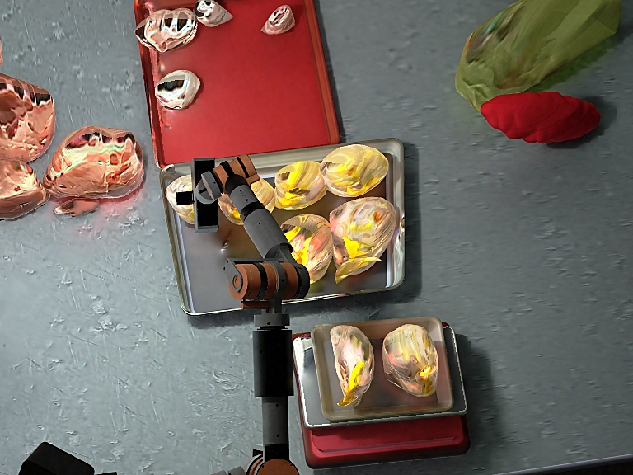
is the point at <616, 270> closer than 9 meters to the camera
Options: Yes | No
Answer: Yes
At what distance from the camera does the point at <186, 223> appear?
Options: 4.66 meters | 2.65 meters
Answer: 4.66 meters
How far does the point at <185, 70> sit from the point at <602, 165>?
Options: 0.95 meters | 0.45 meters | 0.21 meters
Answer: 0.95 meters
